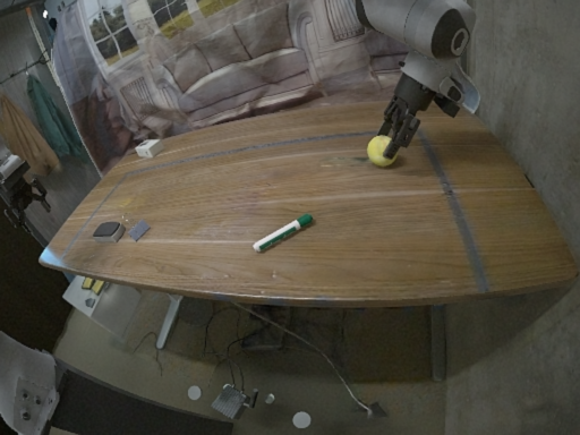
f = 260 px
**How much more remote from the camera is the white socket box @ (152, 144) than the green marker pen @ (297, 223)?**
roughly 46.8 cm

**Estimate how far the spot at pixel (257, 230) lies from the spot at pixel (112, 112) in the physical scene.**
roughly 109.2 cm

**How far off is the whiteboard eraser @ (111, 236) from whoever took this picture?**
roughly 56.3 cm

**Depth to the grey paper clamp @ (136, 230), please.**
roughly 55.9 cm

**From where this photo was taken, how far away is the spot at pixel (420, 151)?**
roughly 55.5 cm

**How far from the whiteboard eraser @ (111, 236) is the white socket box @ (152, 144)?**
roughly 50.1 cm

